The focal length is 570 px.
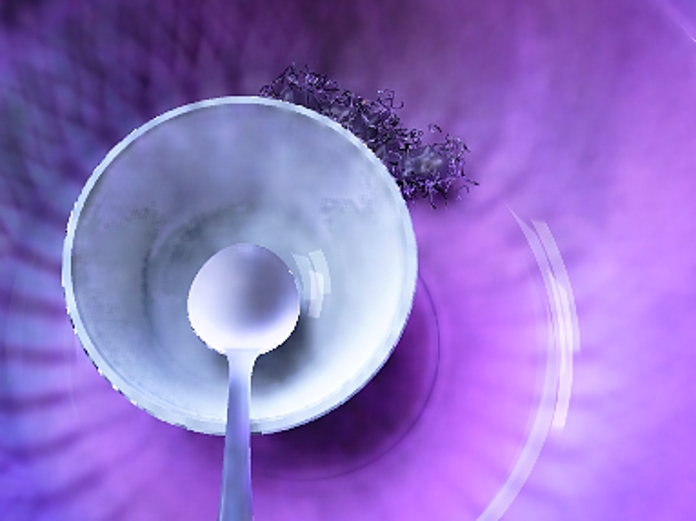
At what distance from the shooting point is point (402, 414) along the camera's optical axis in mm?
205

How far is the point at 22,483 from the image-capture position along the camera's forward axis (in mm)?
162

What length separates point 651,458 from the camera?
0.17 metres

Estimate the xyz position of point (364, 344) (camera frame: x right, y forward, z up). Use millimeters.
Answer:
(5, 165, -24)

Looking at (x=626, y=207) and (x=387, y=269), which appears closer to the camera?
(x=387, y=269)

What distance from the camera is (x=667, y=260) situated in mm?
187

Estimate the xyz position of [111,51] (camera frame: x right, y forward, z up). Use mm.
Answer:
(-87, 194, 81)

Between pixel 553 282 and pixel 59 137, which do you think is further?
pixel 553 282

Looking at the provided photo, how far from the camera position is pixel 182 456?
0.19 metres

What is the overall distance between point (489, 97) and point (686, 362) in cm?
12.7

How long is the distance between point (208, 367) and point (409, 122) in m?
0.13

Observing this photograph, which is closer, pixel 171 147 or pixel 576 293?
pixel 171 147

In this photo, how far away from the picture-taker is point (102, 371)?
0.439 feet

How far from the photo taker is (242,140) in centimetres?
17.9

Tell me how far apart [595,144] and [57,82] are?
0.20m

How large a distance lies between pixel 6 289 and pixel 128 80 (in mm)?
95

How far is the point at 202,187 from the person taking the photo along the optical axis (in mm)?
193

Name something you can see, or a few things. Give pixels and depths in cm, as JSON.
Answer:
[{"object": "small dark scrubber", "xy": [433, 169], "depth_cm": 22.0}, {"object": "long metal spoon", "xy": [262, 311], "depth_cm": 18.6}]
